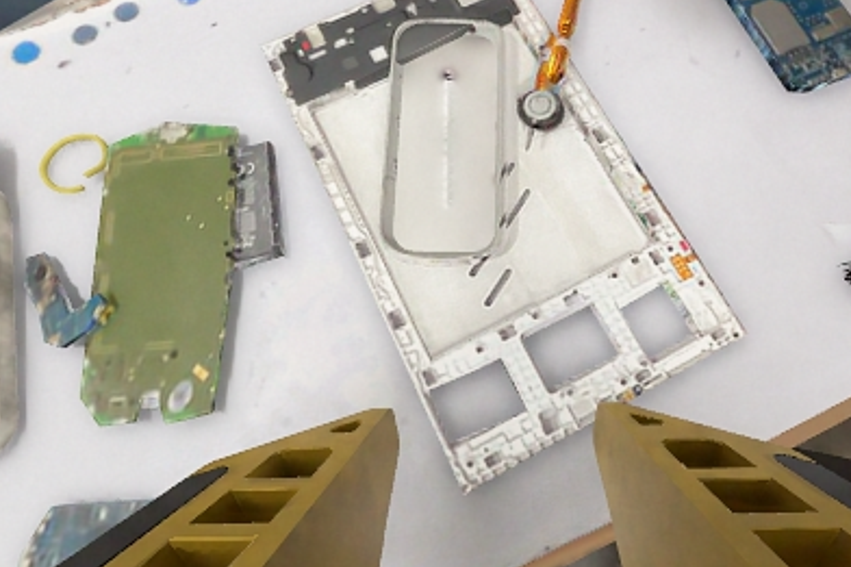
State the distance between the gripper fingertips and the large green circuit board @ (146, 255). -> approx. 6.3 inches
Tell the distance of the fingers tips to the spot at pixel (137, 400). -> approx. 5.6 inches
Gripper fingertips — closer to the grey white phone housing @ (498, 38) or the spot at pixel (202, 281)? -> the spot at pixel (202, 281)
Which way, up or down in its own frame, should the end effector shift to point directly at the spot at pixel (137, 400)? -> down
